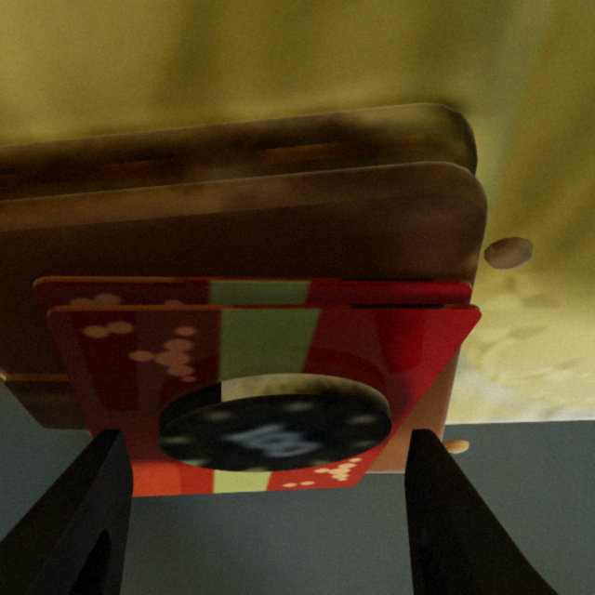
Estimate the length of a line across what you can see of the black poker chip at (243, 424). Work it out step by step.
Physical size ~ 3.7 cm
Opposite edges: (158, 429), (390, 416)
Apparent size = sqrt((390 - 158)**2 + (429 - 416)**2) = 232 px
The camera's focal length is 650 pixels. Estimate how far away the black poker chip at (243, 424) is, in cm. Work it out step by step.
Distance = focal length * physical size / apparent size = 650 * 3.7 / 232 = 10.4 cm
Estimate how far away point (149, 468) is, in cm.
13.1
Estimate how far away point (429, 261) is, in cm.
8.0
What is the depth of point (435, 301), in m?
0.086
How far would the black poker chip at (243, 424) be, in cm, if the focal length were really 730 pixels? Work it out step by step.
Distance = focal length * physical size / apparent size = 730 * 3.7 / 232 = 11.6 cm
